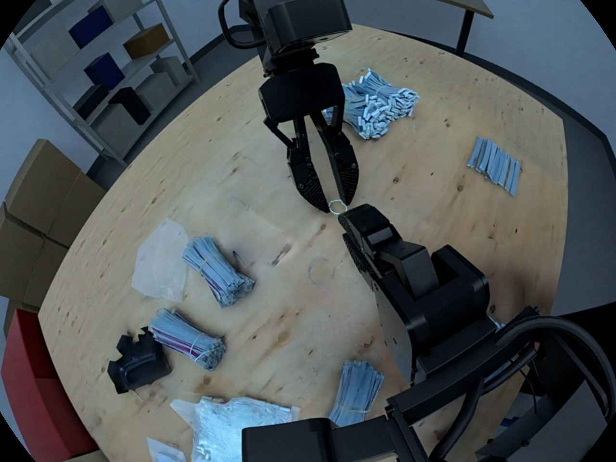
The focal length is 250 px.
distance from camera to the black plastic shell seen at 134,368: 25.3 cm.
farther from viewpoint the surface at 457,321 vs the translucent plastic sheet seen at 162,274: The translucent plastic sheet seen at 162,274.
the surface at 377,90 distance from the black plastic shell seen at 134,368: 58.6 cm.
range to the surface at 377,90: 36.4 cm.
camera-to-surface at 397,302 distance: 11.6 cm.
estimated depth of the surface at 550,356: 7.5 cm.
